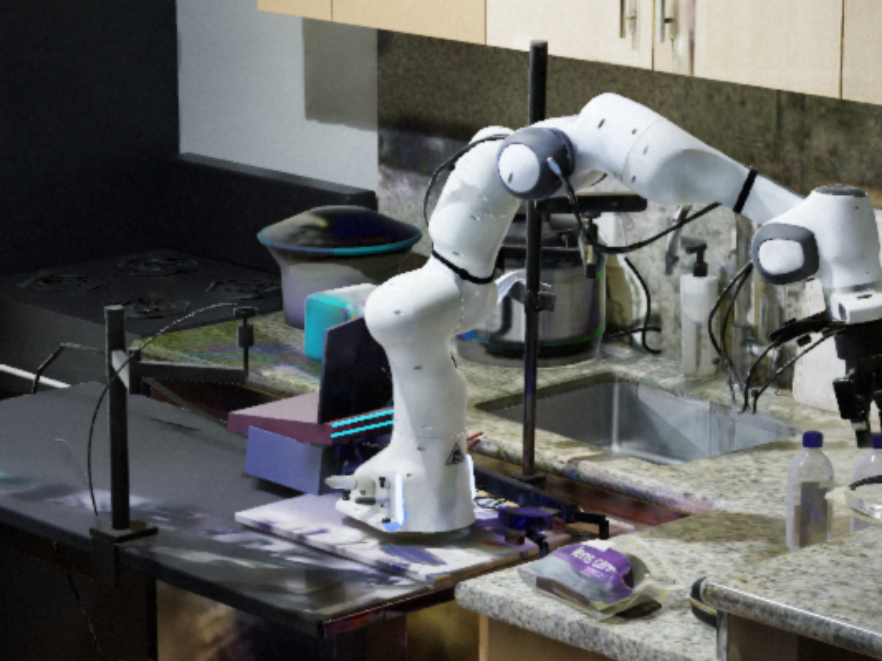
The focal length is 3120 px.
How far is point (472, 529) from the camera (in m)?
4.739
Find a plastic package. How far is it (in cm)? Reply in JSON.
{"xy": [580, 574], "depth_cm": 431.6}
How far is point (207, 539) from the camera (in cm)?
474.2
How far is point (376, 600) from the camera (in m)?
4.458
